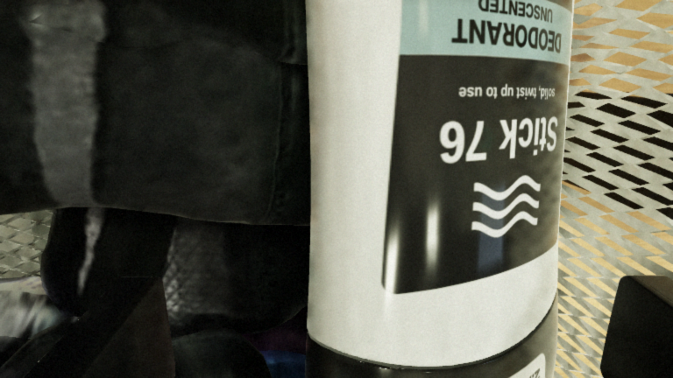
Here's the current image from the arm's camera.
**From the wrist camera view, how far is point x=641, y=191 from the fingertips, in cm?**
39 cm.

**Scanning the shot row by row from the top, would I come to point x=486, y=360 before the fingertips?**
No.

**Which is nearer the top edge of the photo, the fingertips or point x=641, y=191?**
Point x=641, y=191.

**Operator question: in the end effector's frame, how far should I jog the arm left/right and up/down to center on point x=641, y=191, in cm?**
Right: 26 cm and down: 7 cm.

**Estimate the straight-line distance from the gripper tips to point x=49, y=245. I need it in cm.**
8 cm.

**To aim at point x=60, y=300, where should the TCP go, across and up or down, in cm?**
Left: 7 cm and down: 1 cm.

